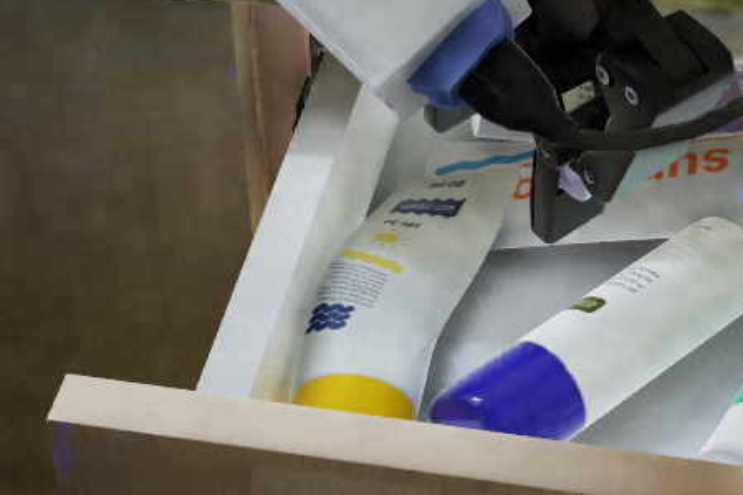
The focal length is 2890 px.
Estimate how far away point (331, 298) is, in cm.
89.7
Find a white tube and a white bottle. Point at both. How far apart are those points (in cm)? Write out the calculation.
White tube: pixel (383, 290), depth ~ 90.4 cm
White bottle: pixel (649, 303), depth ~ 89.0 cm
Gap in the image plane ~ 8.3 cm
Depth gap = 90.4 - 89.0 = 1.4 cm
Distance = sqrt(gap in the image plane**2 + depth gap**2) = sqrt(8.3**2 + 1.4**2) = 8.4 cm
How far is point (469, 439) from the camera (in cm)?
78.2
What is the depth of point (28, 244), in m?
1.04
